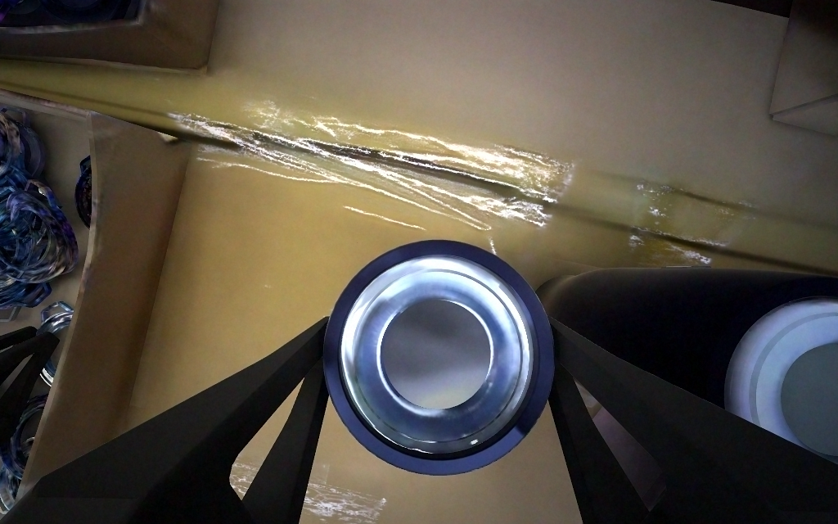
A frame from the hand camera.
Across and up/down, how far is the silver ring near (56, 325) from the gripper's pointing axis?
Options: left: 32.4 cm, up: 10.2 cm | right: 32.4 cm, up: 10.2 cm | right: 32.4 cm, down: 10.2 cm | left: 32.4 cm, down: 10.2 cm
left: 32.4 cm, down: 10.2 cm

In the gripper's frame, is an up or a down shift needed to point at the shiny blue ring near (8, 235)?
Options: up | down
down

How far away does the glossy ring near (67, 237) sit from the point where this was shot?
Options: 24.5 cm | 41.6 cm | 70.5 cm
24.5 cm

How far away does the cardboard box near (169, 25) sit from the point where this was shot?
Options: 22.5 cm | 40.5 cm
22.5 cm

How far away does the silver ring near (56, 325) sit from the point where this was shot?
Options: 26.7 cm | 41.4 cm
26.7 cm

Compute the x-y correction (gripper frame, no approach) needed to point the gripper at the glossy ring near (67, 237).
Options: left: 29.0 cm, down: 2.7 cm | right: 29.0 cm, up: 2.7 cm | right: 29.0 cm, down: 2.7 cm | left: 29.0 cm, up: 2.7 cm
left: 29.0 cm, down: 2.7 cm

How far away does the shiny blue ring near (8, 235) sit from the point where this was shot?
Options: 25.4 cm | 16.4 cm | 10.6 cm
25.4 cm

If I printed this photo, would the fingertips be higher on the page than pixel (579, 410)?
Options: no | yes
yes

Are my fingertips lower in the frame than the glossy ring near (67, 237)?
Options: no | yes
yes

